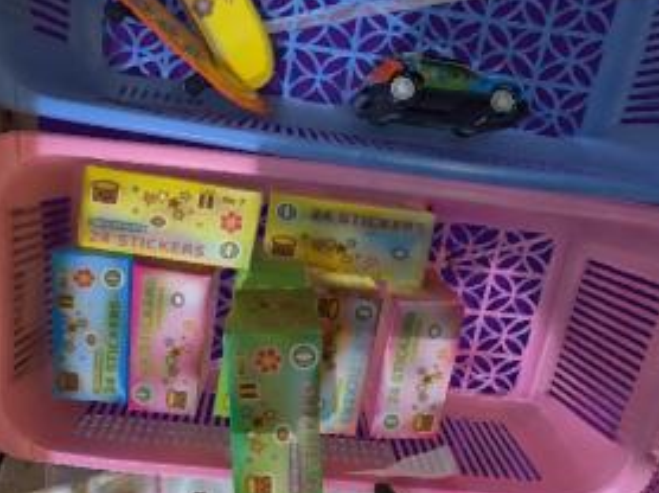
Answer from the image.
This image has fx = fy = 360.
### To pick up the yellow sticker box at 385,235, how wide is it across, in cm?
3.3 cm

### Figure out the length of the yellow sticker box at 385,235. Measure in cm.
6.4 cm

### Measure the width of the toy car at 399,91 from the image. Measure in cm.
3.2 cm

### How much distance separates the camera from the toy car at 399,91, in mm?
133 mm

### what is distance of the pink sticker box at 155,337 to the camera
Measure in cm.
14.7 cm

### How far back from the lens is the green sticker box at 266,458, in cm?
12.0 cm

